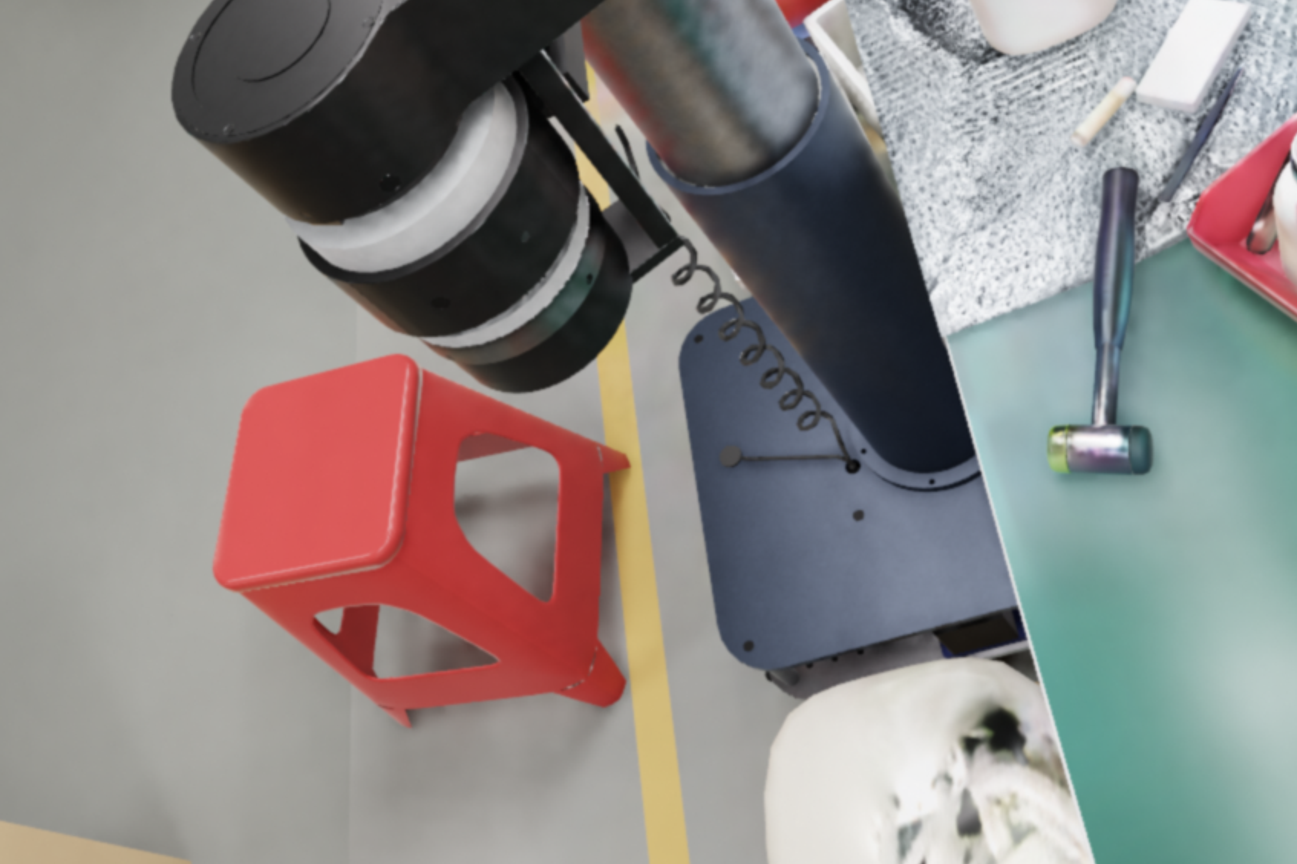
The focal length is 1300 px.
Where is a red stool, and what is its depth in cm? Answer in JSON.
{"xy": [385, 495], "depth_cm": 150.5}
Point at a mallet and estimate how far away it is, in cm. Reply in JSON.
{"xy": [1120, 457], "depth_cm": 81.8}
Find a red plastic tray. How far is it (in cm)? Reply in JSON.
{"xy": [1221, 222], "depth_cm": 84.9}
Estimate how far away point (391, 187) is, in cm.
40.7
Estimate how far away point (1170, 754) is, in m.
0.753
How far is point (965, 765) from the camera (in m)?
1.094
